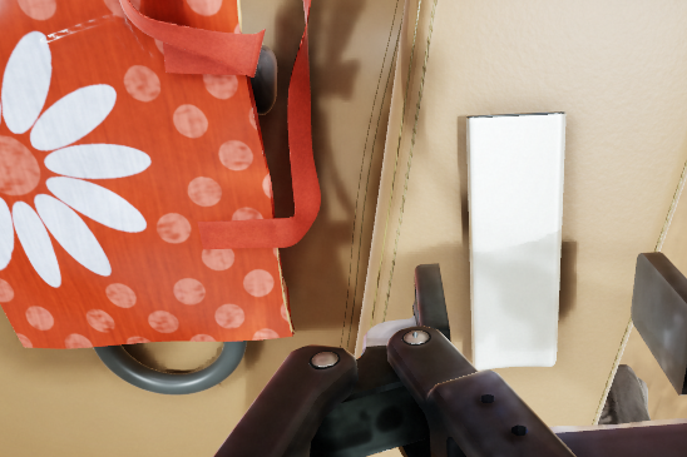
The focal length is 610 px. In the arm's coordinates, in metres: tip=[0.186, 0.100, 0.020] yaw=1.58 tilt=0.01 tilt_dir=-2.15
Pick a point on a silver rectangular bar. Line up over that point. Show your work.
Silver rectangular bar: pixel (520, 259)
Spot straight below the gripper: (515, 244)
Offset right in the picture ~ 0.002 m
Offset up in the picture ~ -0.005 m
Picture right, in the arm's axes = (cos(yaw), sin(yaw)) = (cos(1.58), sin(1.58)) = (-0.009, 1.000)
Picture up, in the arm's axes = (-sin(yaw), cos(yaw)) = (-1.000, -0.009)
Move = offset right * picture right + offset up * picture up = 0.002 * (-0.009, 1.000) + (-0.005) * (-1.000, -0.009) = (0.005, 0.002) m
Target = tip + move = (0.186, 0.100) + (0.005, 0.002) = (0.191, 0.102) m
Length of the move = sqrt(0.005**2 + 0.002**2) = 0.005 m
Lined up before the move (within 0.02 m)? 0.005 < 0.02, so yes
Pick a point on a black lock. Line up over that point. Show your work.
Black lock: pixel (152, 376)
Spot straight below the gripper: (515, 244)
Offset right in the picture ~ -0.249 m
Offset up in the picture ~ -0.189 m
Picture right, in the arm's axes = (cos(yaw), sin(yaw)) = (cos(1.58), sin(1.58)) = (-0.009, 1.000)
Picture up, in the arm's axes = (-sin(yaw), cos(yaw)) = (-1.000, -0.009)
Move = offset right * picture right + offset up * picture up = -0.249 * (-0.009, 1.000) + (-0.189) * (-1.000, -0.009) = (0.191, -0.247) m
Target = tip + move = (0.186, 0.100) + (0.191, -0.247) = (0.377, -0.147) m
Length of the move = sqrt(0.191**2 + (-0.247)**2) = 0.312 m
Lined up before the move (within 0.02 m)? 0.312 >= 0.02, so no
